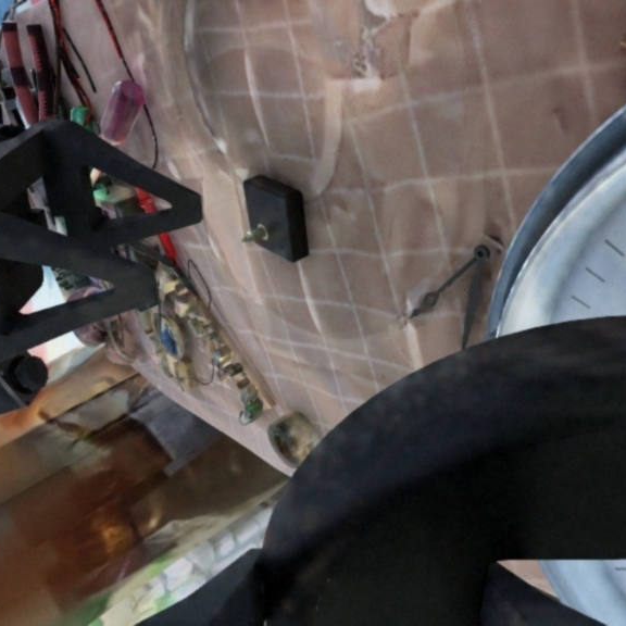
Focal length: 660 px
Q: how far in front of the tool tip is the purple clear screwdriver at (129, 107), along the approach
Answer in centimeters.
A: 39.1 centimeters.
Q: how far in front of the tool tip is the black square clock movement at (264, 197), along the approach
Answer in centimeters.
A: 29.3 centimeters.
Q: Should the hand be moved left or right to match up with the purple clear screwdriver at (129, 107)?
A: Left.
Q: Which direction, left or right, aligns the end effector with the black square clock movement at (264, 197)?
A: Left.
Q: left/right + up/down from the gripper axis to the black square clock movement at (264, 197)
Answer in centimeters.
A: Left: 5.6 centimeters; up: 5.4 centimeters.
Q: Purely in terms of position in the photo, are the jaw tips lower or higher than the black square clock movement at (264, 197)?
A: Lower.
